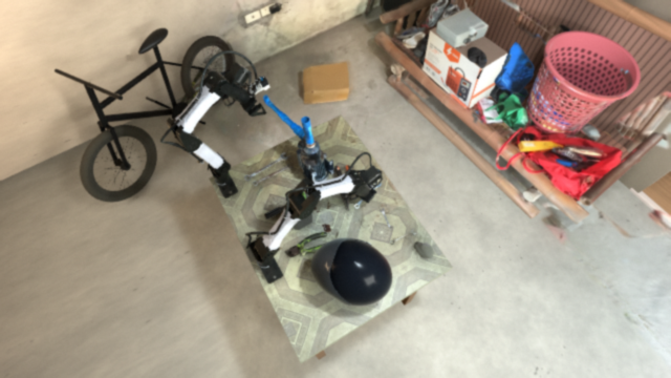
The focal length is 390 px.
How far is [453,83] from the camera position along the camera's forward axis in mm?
2525

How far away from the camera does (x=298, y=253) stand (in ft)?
5.403

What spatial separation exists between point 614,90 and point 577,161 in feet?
1.378

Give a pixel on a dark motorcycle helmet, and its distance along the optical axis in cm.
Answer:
(362, 264), 135.5 cm

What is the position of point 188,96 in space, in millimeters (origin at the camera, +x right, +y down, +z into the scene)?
(-1066, -671, 2817)

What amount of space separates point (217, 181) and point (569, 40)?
202.0cm

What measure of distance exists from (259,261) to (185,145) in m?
0.536

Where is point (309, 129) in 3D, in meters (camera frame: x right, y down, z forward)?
(-0.100, -0.230, 1.509)

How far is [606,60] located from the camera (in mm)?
2125

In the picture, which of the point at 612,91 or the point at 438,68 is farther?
the point at 438,68

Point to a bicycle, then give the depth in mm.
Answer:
(90, 183), 2379 mm

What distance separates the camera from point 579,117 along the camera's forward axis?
2112 millimetres

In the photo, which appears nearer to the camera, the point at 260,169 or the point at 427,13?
the point at 260,169

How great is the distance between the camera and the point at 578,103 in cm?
200.8

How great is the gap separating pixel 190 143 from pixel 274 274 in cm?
61.6

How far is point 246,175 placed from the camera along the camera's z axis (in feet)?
6.060

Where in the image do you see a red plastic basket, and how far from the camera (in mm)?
(589, 60), 2190 mm

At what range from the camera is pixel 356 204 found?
174.9 centimetres

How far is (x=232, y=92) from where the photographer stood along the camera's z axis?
58.17 inches

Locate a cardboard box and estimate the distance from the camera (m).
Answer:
(337, 82), 3.109 m

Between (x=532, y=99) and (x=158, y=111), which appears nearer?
(x=532, y=99)

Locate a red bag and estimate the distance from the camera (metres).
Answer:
(571, 169), 2.173 metres
